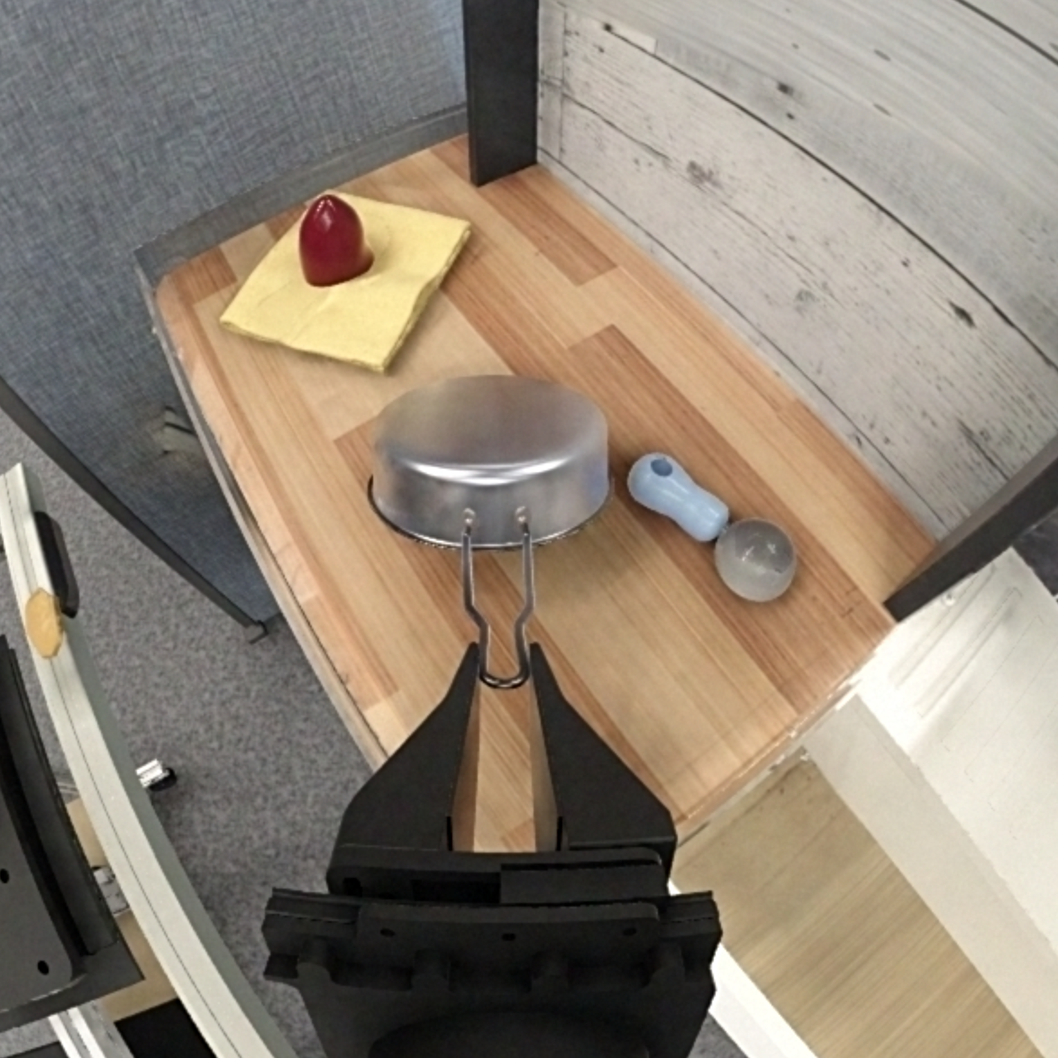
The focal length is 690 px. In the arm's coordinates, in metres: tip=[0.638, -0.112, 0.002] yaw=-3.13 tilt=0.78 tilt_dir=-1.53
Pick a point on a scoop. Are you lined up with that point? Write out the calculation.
Scoop: pixel (754, 554)
Where the gripper would land, going straight down: (511, 703)
Offset right in the image ≈ 0.097 m
Offset up in the image ≈ 0.052 m
Image right, in the arm's axes = (cos(yaw), sin(yaw)) = (cos(-3.13), sin(-3.13)) = (-1.000, -0.012)
Image up, in the arm's axes = (-sin(yaw), cos(yaw)) = (0.012, -1.000)
Move = offset right × image right + offset up × image up = 0.097 × (-1.000, -0.012) + 0.052 × (0.012, -1.000) = (-0.096, -0.053) m
Goal = tip + move = (0.638, -0.112) + (-0.096, -0.053) = (0.542, -0.165) m
Length of the move = √((-0.096)² + (-0.053)²) = 0.110 m
Lined up (within 0.02 m)? 0.110 ≥ 0.02, so no
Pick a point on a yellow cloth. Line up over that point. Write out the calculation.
Yellow cloth: pixel (397, 294)
Where the gripper would land, going straight down: (511, 703)
Offset right in the image ≈ -0.058 m
Offset up in the image ≈ 0.200 m
Image right, in the arm's axes = (cos(yaw), sin(yaw)) = (cos(-3.13), sin(-3.13)) = (-1.000, -0.012)
Image up, in the arm's axes = (-sin(yaw), cos(yaw)) = (0.012, -1.000)
Move = offset right × image right + offset up × image up = -0.058 × (-1.000, -0.012) + 0.200 × (0.012, -1.000) = (0.060, -0.199) m
Goal = tip + move = (0.638, -0.112) + (0.060, -0.199) = (0.698, -0.311) m
Length of the move = √(0.060² + (-0.199)²) = 0.208 m
Lined up to begin with (within 0.02 m)? 0.208 ≥ 0.02, so no
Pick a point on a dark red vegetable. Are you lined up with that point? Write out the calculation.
Dark red vegetable: pixel (334, 242)
Where the gripper would land, going straight down: (511, 703)
Offset right in the image ≈ -0.088 m
Offset up in the image ≈ 0.214 m
Image right, in the arm's axes = (cos(yaw), sin(yaw)) = (cos(-3.13), sin(-3.13)) = (-1.000, -0.012)
Image up, in the arm's axes = (-sin(yaw), cos(yaw)) = (0.012, -1.000)
Move = offset right × image right + offset up × image up = -0.088 × (-1.000, -0.012) + 0.214 × (0.012, -1.000) = (0.091, -0.213) m
Goal = tip + move = (0.638, -0.112) + (0.091, -0.213) = (0.729, -0.325) m
Length of the move = √(0.091² + (-0.213)²) = 0.232 m
Lined up (within 0.02 m)? 0.232 ≥ 0.02, so no
